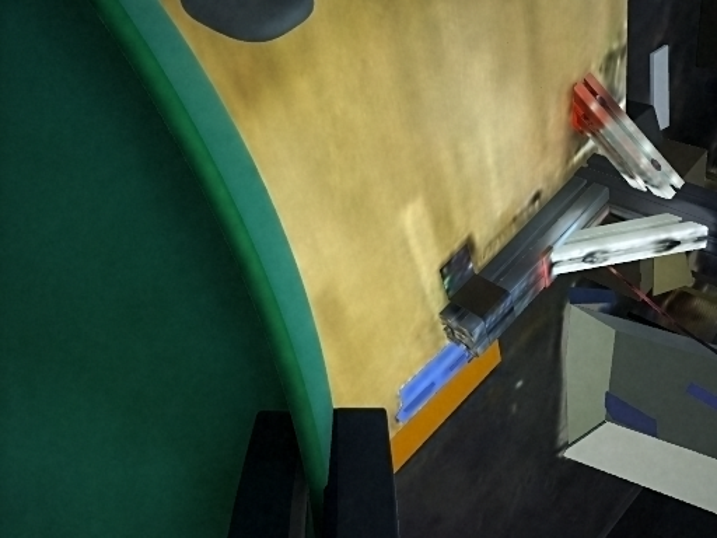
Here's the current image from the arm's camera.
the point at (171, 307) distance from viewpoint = 8.2 centimetres.
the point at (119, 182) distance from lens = 7.8 centimetres.
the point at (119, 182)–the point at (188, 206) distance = 0.9 centimetres.
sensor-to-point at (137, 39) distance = 5.0 centimetres.
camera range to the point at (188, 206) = 7.5 centimetres.
